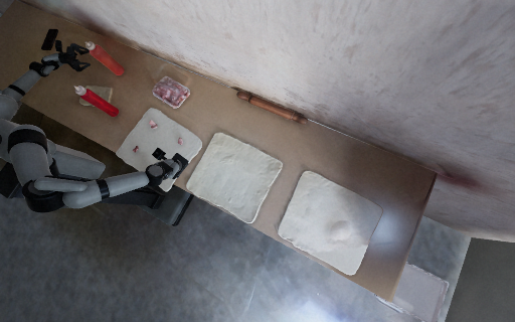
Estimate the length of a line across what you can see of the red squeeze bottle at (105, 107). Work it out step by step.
Actual size ≈ 20.1 cm
Edges: (85, 93), (117, 115)
Size in the image = √((117 - 85)² + (115 - 93)²) = 39 px
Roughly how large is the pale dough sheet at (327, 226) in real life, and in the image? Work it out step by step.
Actual size ≈ 34.9 cm
Edges: (313, 255), (346, 188)
Size in the image = √((346 - 313)² + (255 - 188)²) = 75 px
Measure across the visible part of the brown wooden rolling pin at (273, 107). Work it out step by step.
Actual size ≈ 41.0 cm
Edges: (237, 93), (307, 122)
Size in the image = √((307 - 237)² + (122 - 93)²) = 76 px
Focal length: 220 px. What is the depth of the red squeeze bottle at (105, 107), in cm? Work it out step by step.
Depth = focal length × actual size / size in the image = 220 × 20.1 / 39 = 113.4 cm
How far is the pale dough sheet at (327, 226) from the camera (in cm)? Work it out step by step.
Depth = focal length × actual size / size in the image = 220 × 34.9 / 75 = 102.4 cm
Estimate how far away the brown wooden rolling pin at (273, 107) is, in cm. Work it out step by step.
Depth = focal length × actual size / size in the image = 220 × 41.0 / 76 = 118.7 cm
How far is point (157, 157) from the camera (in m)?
0.933
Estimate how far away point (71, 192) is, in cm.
61.4
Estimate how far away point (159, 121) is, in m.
1.257
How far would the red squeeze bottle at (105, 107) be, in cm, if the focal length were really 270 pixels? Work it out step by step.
Depth = focal length × actual size / size in the image = 270 × 20.1 / 39 = 139.2 cm
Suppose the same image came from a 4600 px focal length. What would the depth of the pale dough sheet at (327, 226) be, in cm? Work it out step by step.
Depth = focal length × actual size / size in the image = 4600 × 34.9 / 75 = 2140.5 cm
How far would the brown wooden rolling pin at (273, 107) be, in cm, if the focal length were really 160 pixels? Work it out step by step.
Depth = focal length × actual size / size in the image = 160 × 41.0 / 76 = 86.3 cm
